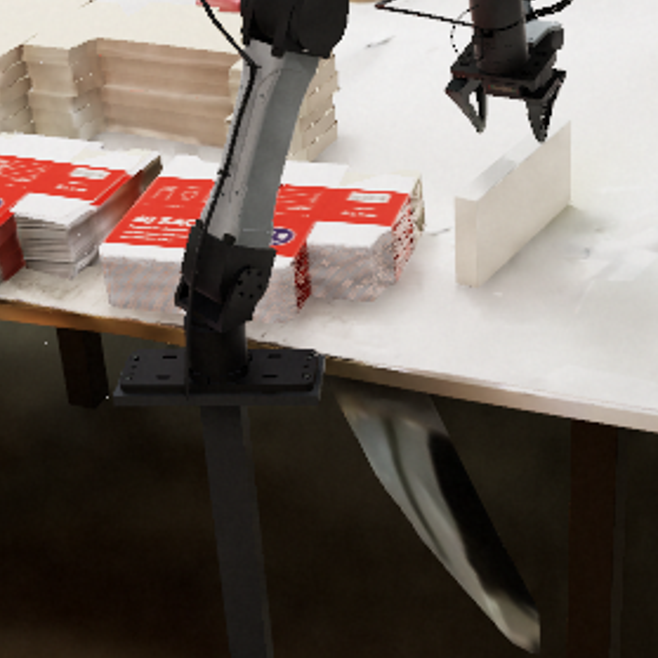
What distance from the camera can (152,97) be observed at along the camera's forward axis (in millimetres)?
2237

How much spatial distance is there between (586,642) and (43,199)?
0.943 m

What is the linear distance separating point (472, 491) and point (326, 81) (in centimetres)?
69.5

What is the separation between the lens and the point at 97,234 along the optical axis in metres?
1.933

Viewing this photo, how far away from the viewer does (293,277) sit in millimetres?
1796

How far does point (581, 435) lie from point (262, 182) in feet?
2.148

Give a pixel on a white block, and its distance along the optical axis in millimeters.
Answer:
[545, 178], 1939 millimeters

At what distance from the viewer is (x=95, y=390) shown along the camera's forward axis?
3.203 metres

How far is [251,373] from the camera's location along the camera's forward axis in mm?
1676

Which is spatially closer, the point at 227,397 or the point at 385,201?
the point at 227,397

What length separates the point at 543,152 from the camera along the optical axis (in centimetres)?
191.6

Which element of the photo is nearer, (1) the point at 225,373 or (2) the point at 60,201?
(1) the point at 225,373

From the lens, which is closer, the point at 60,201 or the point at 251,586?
the point at 251,586

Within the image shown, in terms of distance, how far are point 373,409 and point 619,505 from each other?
20.41 inches

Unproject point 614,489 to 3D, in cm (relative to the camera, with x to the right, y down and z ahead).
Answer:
(36.2, 20.3, 208.7)

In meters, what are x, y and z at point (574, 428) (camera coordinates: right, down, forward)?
(0.308, 0.124, 2.066)

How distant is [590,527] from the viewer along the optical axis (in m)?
2.132

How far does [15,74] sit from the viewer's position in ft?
7.327
